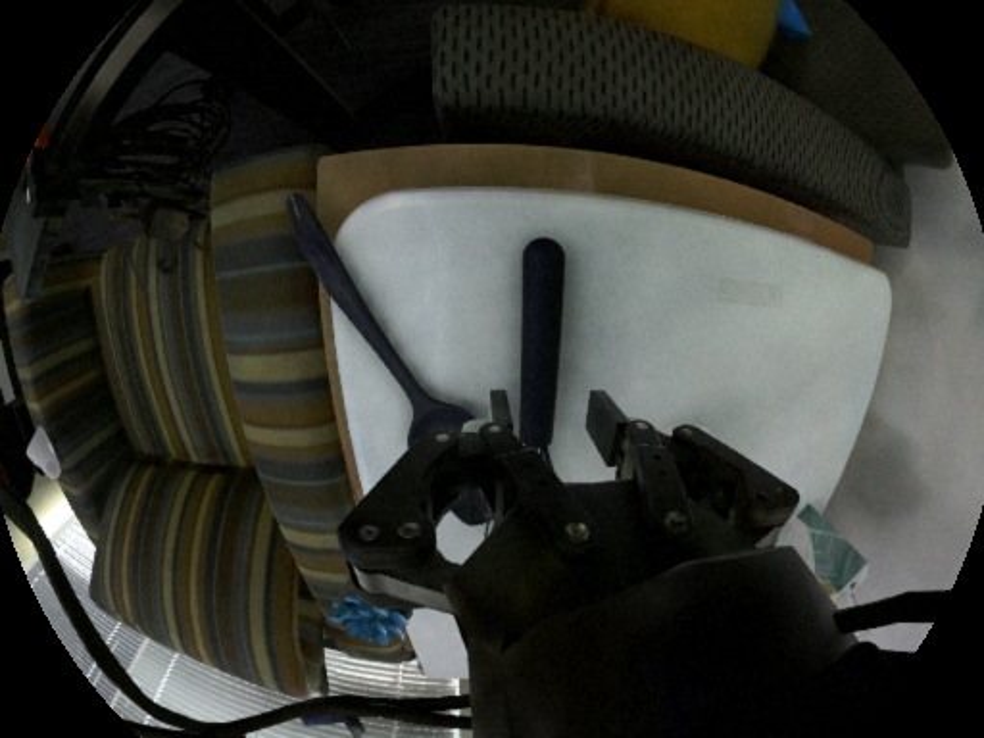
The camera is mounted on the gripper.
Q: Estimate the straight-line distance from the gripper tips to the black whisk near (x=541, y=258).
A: approx. 7.6cm
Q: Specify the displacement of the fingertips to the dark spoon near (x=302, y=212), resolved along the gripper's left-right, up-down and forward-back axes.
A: 13.9cm to the left, 10.5cm up, 5.1cm forward
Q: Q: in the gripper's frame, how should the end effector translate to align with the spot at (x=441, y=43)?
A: 6.1cm to the left, 25.0cm up
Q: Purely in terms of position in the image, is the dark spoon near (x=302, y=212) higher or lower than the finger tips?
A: higher
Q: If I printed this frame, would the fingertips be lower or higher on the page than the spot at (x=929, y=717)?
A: higher
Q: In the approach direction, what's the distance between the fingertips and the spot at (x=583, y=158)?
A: approx. 8.9cm
